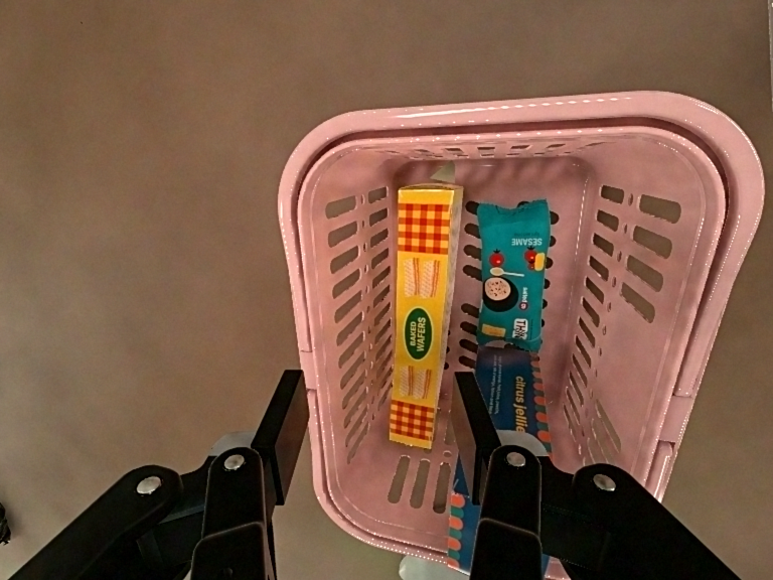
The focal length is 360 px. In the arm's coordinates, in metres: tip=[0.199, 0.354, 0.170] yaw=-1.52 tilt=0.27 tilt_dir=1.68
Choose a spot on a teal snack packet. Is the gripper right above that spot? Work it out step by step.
Teal snack packet: pixel (520, 312)
Spot straight below the gripper: (429, 287)
Offset right in the image ≈ 0.066 m
Offset up in the image ≈ -0.033 m
Image right, in the arm's axes = (cos(yaw), sin(yaw)) = (cos(-1.52), sin(-1.52)) = (0.051, -0.999)
Image up, in the arm's axes = (-sin(yaw), cos(yaw)) = (0.999, 0.051)
Move = offset right · image right + offset up · image up = 0.066 · (0.051, -0.999) + (-0.033) · (0.999, 0.051) = (-0.030, -0.068) m
Goal = tip + move = (0.199, 0.354) + (-0.030, -0.068) = (0.169, 0.286) m
Distance to move = √((-0.030)² + (-0.068)²) = 0.074 m
Lined up (within 0.02 m)? 0.074 ≥ 0.02, so no
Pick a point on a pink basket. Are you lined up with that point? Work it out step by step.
Pink basket: pixel (660, 390)
Spot straight below the gripper: (429, 287)
Offset right in the image ≈ 0.120 m
Offset up in the image ≈ -0.020 m
Image right, in the arm's axes = (cos(yaw), sin(yaw)) = (cos(-1.52), sin(-1.52)) = (0.051, -0.999)
Image up, in the arm's axes = (-sin(yaw), cos(yaw)) = (0.999, 0.051)
Move = offset right · image right + offset up · image up = 0.120 · (0.051, -0.999) + (-0.020) · (0.999, 0.051) = (-0.014, -0.121) m
Goal = tip + move = (0.199, 0.354) + (-0.014, -0.121) = (0.185, 0.233) m
Distance to move = √((-0.014)² + (-0.121)²) = 0.122 m
Lined up (within 0.02 m)? 0.122 ≥ 0.02, so no
